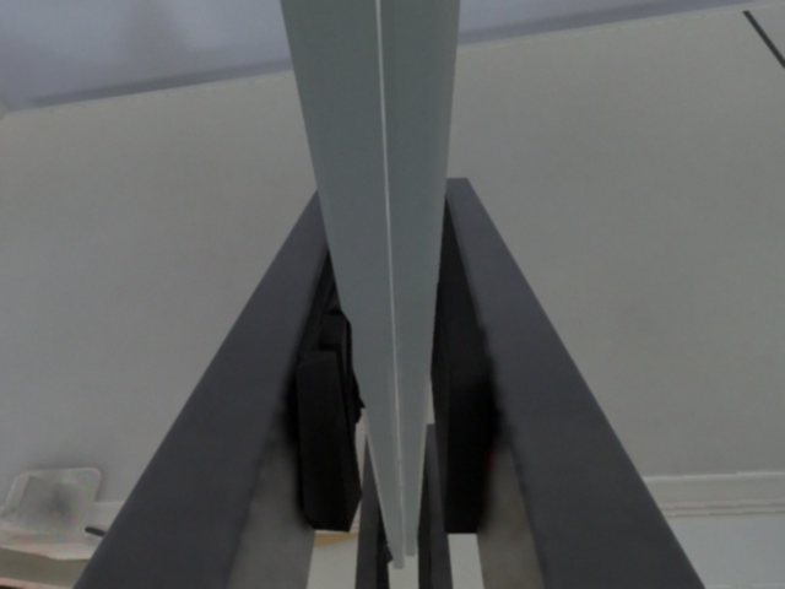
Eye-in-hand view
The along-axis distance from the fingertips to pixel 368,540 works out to 1.9cm.
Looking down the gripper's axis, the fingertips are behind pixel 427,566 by 1.4cm.
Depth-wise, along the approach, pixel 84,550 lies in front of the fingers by 10.5cm.
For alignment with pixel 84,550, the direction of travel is left.
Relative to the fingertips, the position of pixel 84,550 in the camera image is lower.
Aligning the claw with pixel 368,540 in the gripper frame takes 0.8cm left and 10.3cm down.
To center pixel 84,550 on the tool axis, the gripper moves 17.4cm left and 23.4cm down.
